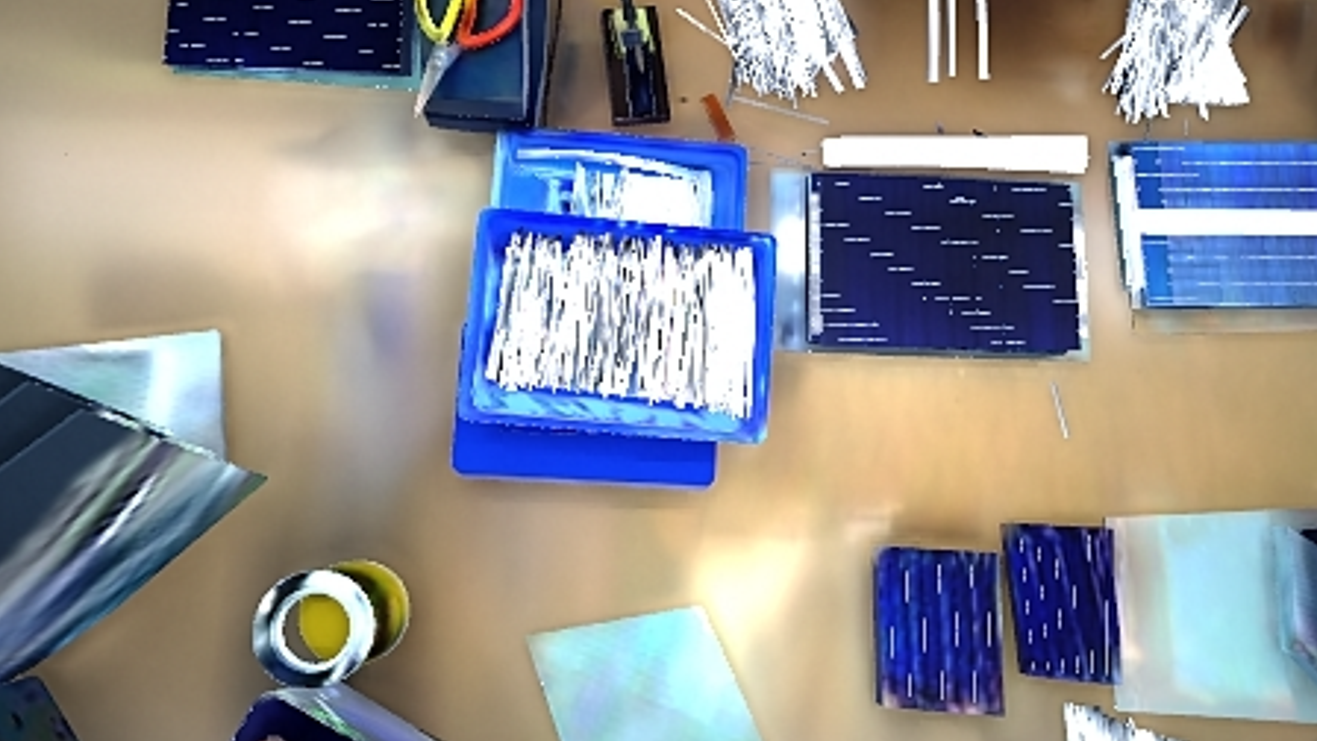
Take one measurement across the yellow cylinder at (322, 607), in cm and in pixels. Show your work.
Physical size ≈ 11.4 cm
Edge pixels: (304, 570), (354, 670)
Size in the image = √((354 − 304)² + (670 − 570)²) = 112 px
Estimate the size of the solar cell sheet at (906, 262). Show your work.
Physical size ≈ 33.6 cm
Edge pixels: (811, 261), (1084, 266)
Size in the image = √((1084 − 811)² + (266 − 261)²) = 273 px
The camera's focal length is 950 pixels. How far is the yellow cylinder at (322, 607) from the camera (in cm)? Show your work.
Distance = focal length × physical size / size in the image = 950 × 11.4 / 112 = 96.7 cm
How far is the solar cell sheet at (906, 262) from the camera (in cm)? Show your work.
Distance = focal length × physical size / size in the image = 950 × 33.6 / 273 = 116.9 cm
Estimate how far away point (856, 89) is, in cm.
121.0
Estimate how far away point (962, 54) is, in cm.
122.8
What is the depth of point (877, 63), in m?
1.22
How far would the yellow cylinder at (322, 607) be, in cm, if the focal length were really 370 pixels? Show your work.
Distance = focal length × physical size / size in the image = 370 × 11.4 / 112 = 37.7 cm
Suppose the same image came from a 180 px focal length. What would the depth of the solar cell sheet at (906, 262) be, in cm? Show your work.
Distance = focal length × physical size / size in the image = 180 × 33.6 / 273 = 22.2 cm
